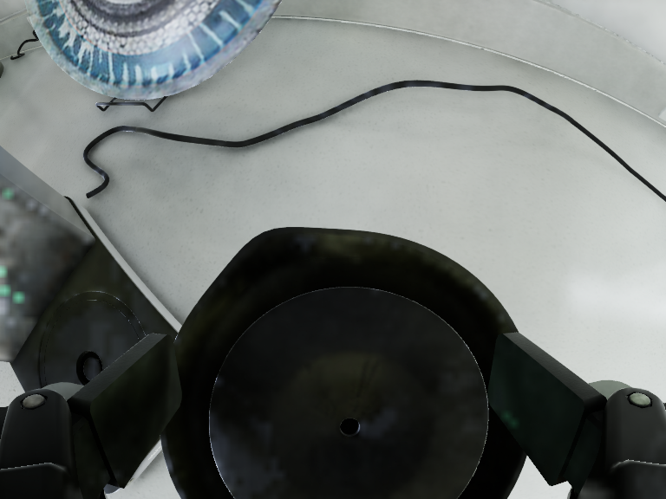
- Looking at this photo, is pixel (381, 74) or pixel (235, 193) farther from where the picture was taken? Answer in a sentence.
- Pixel (381, 74) is further away.
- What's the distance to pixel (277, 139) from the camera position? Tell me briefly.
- Roughly 33.9 centimetres.
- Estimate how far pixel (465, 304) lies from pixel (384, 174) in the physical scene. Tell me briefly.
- roughly 22.4 centimetres
